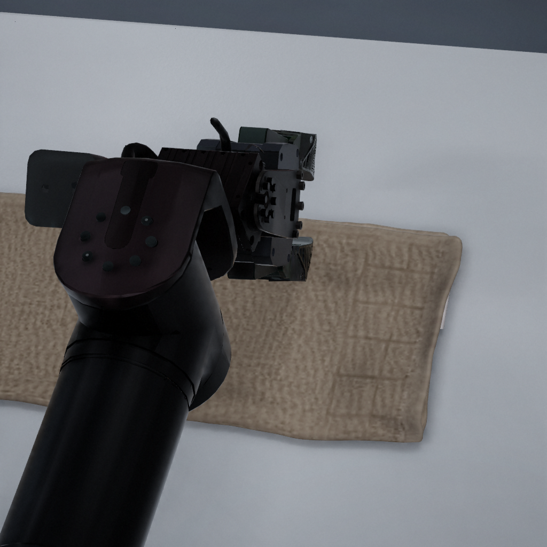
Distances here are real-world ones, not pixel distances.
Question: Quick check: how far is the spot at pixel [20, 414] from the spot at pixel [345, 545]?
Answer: Close to 0.26 m.

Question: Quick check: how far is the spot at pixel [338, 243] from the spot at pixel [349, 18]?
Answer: Close to 1.14 m.

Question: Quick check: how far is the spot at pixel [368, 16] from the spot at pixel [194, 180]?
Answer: Close to 1.48 m.

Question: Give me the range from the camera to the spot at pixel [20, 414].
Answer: 1.56 m or so.

